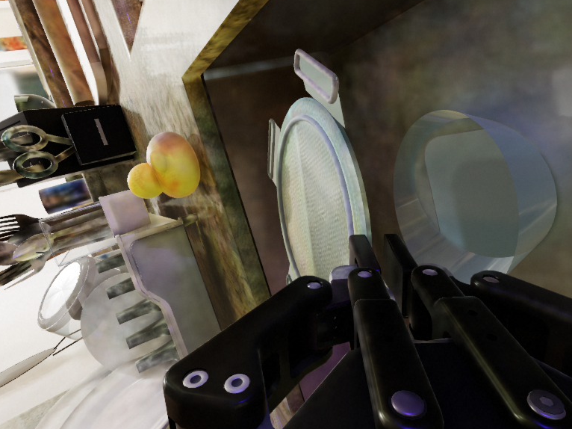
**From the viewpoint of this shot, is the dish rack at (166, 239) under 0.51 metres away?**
yes

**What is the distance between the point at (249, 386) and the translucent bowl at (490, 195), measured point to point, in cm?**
It's about 25.7 centimetres.

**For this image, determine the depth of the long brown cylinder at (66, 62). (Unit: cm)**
The depth is 77.0 centimetres.

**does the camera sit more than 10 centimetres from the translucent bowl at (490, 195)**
yes

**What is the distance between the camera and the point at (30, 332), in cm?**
Around 143.6 centimetres.

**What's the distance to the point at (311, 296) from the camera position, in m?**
0.110 metres.

